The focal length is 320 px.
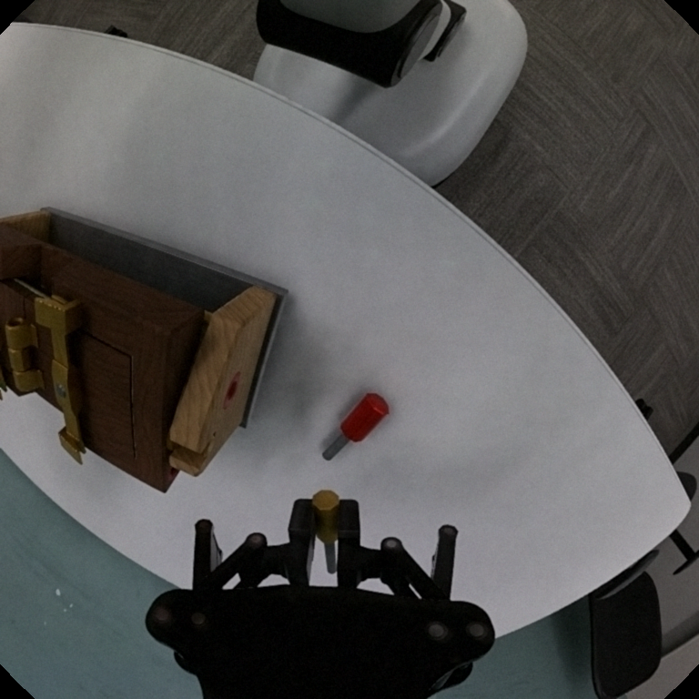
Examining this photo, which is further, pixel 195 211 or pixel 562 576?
pixel 562 576

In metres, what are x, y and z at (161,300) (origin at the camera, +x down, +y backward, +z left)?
(-0.018, -0.105, 0.069)

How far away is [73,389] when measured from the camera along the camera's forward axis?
9.9cm

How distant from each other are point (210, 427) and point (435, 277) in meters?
0.124

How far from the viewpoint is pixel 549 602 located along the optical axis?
0.326m

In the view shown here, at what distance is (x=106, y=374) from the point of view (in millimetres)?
100

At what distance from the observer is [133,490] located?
258mm

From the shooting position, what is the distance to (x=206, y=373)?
0.362ft

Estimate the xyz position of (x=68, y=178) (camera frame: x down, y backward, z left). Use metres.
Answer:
(-0.115, -0.138, 0.190)

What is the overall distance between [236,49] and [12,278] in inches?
40.26

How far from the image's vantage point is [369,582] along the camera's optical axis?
287mm

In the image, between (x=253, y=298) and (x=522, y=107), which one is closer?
(x=253, y=298)

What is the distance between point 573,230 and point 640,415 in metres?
0.860

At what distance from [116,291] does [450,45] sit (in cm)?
70.2

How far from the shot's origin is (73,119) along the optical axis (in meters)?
0.120

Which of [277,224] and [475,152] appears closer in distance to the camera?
[277,224]

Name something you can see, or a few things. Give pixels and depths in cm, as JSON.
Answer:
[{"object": "hinge pin", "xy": [327, 504], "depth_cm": 11.0}, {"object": "lock pin", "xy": [369, 419], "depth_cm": 17.3}]

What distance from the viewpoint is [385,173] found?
0.136 metres
